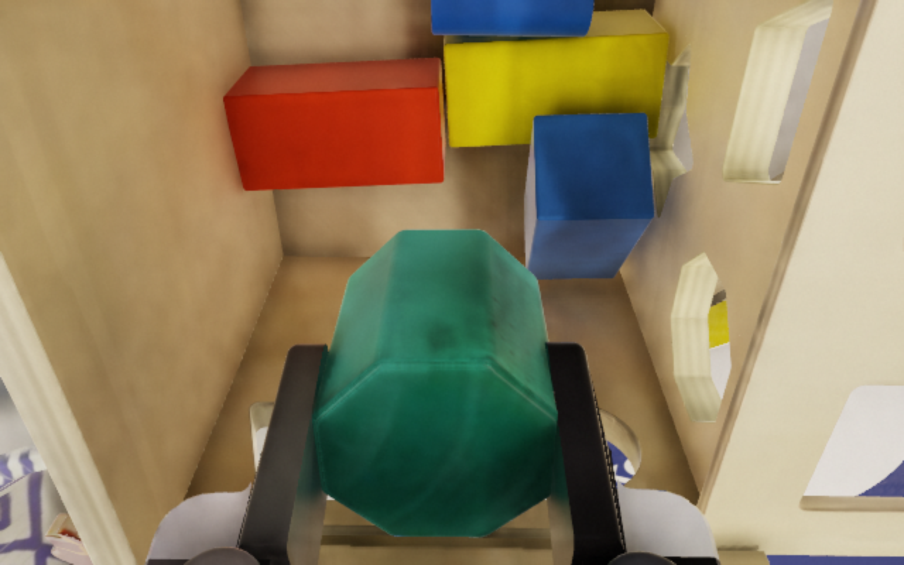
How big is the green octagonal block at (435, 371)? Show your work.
Physical size ≈ 5.4 cm
Endpoints: (435, 228), (435, 536)
Size in pixels = 536 − 228 = 308 px
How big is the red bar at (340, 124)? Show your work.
Physical size ≈ 6.0 cm
Endpoints: (229, 130), (444, 119)
Size in pixels = √((444 − 229)² + (130 − 119)²) = 215 px
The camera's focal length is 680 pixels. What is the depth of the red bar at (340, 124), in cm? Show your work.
Depth = focal length × physical size ÷ size in pixels = 680 × 6.0 ÷ 215 = 19.0 cm
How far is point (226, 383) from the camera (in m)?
0.19
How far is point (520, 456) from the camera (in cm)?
10.5
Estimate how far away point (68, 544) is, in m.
0.30
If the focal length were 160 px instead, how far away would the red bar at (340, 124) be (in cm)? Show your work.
Depth = focal length × physical size ÷ size in pixels = 160 × 6.0 ÷ 215 = 4.5 cm
